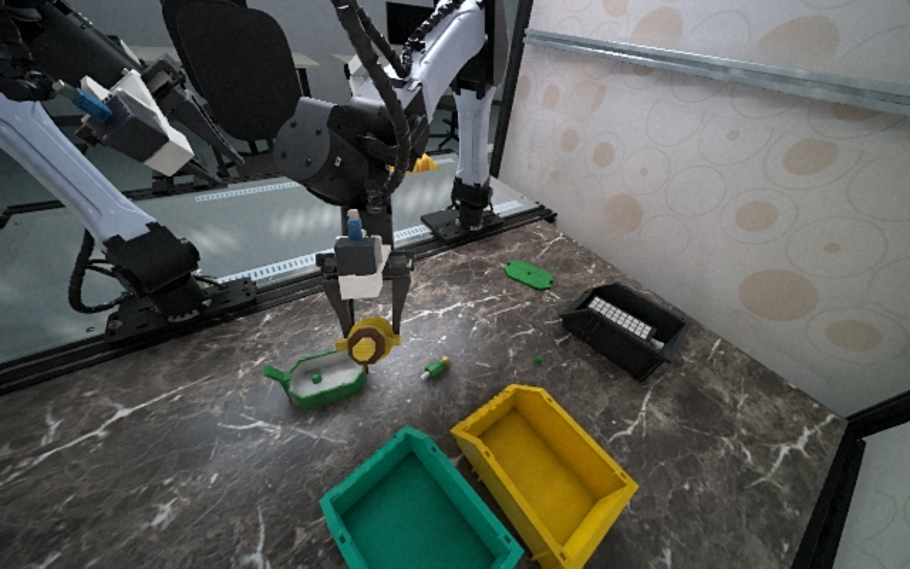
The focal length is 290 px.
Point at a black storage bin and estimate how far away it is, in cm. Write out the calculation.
Location: (671, 334)
Endpoints: (604, 356), (642, 294)
Size in the image = sqrt((642 - 604)**2 + (356 - 294)**2) = 73 px
Physical size ~ 13.8 cm
Depth = focal length * physical size / size in the image = 290 * 13.8 / 73 = 54.8 cm
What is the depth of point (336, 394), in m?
0.419
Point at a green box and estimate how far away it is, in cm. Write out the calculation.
Location: (322, 363)
Endpoints: (312, 355), (323, 405)
Size in the image = sqrt((323 - 312)**2 + (405 - 355)**2) = 51 px
Physical size ~ 7.5 cm
Depth = focal length * physical size / size in the image = 290 * 7.5 / 51 = 42.6 cm
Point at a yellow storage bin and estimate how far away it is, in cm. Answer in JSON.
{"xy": [541, 450], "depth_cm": 40.6}
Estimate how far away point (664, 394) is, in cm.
49.1
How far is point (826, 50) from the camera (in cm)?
43.1
